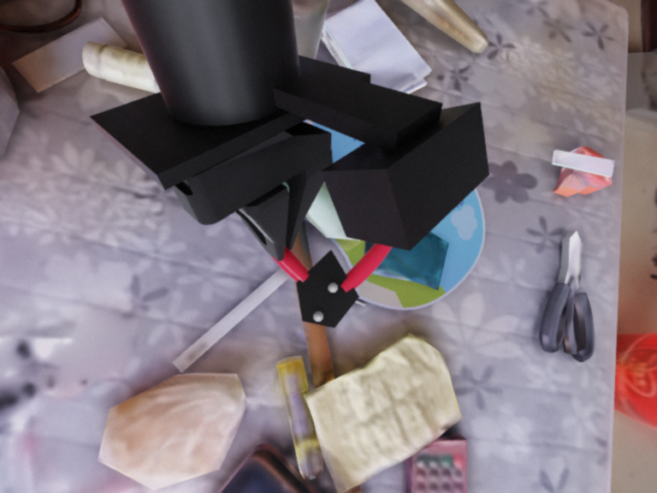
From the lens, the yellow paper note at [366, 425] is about 24.6 cm away.
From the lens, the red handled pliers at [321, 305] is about 20.0 cm away.
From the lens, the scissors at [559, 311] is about 29.1 cm away.
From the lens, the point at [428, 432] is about 25.0 cm away.
